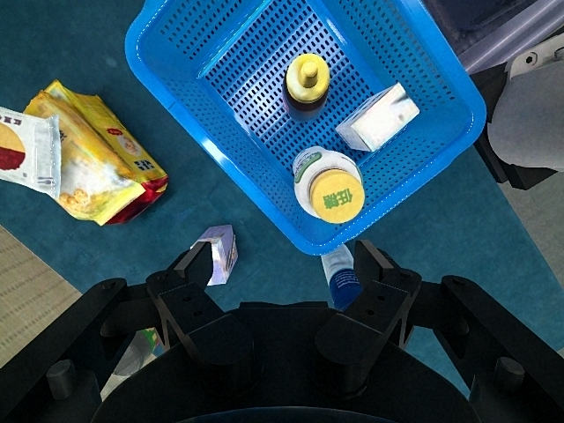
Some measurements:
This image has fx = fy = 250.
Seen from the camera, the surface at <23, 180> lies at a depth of 27.2 centimetres.
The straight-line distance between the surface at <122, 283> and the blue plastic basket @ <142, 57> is 27.9 centimetres.
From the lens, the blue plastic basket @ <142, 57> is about 27.1 centimetres away.
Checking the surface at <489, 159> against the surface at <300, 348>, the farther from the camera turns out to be the surface at <489, 159>.
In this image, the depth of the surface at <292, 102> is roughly 25.8 centimetres.
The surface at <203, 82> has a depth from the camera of 36.4 centimetres.
